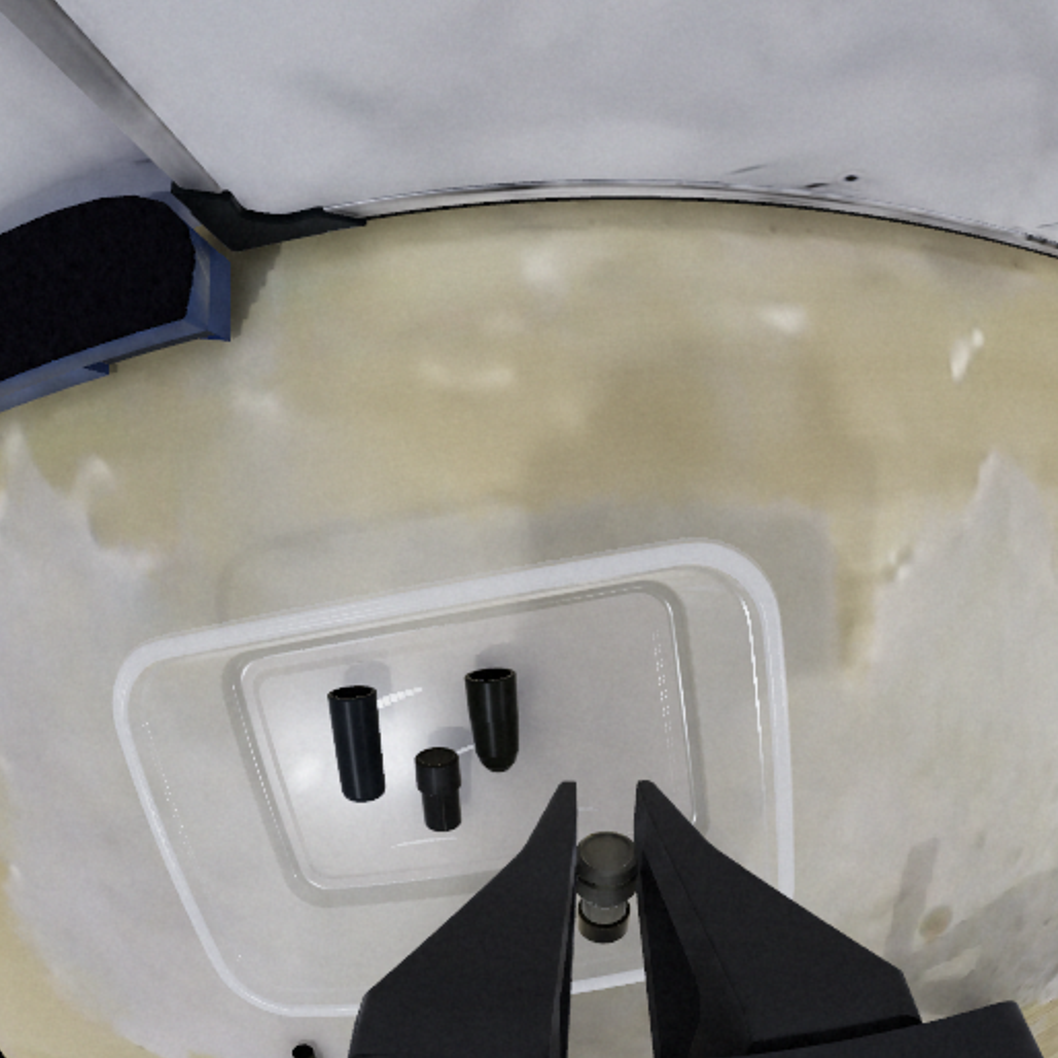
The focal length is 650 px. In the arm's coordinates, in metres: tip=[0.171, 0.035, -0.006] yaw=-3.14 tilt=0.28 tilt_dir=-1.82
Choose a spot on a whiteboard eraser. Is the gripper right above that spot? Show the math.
Whiteboard eraser: at (13, 313)
Going straight down, the gripper lands at: (578, 706)
Gap right in the picture ≈ -0.164 m
Gap up in the picture ≈ 0.123 m
Picture right, in the arm's axes = (cos(yaw), sin(yaw)) = (cos(-3.14), sin(-3.14)) = (-1.000, -0.002)
Picture up, in the arm's axes = (-sin(yaw), cos(yaw)) = (0.002, -1.000)
Move = gap right × picture right + gap up × picture up = -0.164 × (-1.000, -0.002) + 0.123 × (0.002, -1.000) = (0.164, -0.123) m
Goal = tip + move = (0.171, 0.035) + (0.164, -0.123) = (0.335, -0.088) m
Length of the move = √(0.164² + (-0.123)²) = 0.205 m
Lined up (within 0.02 m)? 0.205 ≥ 0.02, so no
